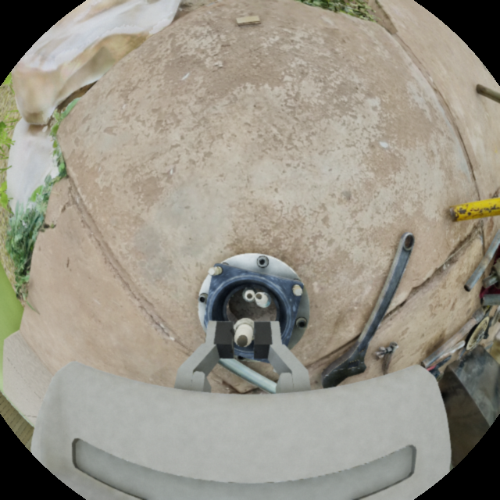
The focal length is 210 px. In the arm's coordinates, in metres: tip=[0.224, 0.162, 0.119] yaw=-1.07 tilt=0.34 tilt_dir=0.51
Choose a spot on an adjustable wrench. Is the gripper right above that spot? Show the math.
Adjustable wrench: pixel (353, 366)
Spot straight below the gripper: (246, 273)
Error right in the picture ≈ 0.184 m
Error up in the picture ≈ -0.192 m
Picture right, in the arm's axes = (cos(yaw), sin(yaw)) = (cos(-1.07), sin(-1.07)) = (0.480, -0.877)
Picture up, in the arm's axes = (-sin(yaw), cos(yaw)) = (0.877, 0.480)
Move = error right × picture right + error up × picture up = 0.184 × (0.480, -0.877) + (-0.192) × (0.877, 0.480) = (-0.080, -0.254) m
New position = tip + move = (0.224, 0.162) + (-0.080, -0.254) = (0.144, -0.092) m
Distance to move = √((-0.080)² + (-0.254)²) = 0.266 m
Lined up (within 0.02 m)? 0.266 ≥ 0.02, so no
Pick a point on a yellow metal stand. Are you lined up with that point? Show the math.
Yellow metal stand: pixel (458, 212)
Spot straight below the gripper: (246, 273)
Error right in the picture ≈ 0.339 m
Error up in the picture ≈ 0.084 m
Picture right, in the arm's axes = (cos(yaw), sin(yaw)) = (cos(-1.07), sin(-1.07)) = (0.480, -0.877)
Picture up, in the arm's axes = (-sin(yaw), cos(yaw)) = (0.877, 0.480)
Move = error right × picture right + error up × picture up = 0.339 × (0.480, -0.877) + 0.084 × (0.877, 0.480) = (0.236, -0.257) m
New position = tip + move = (0.224, 0.162) + (0.236, -0.257) = (0.460, -0.095) m
Distance to move = √(0.236² + (-0.257)²) = 0.349 m
Lined up (within 0.02 m)? 0.349 ≥ 0.02, so no
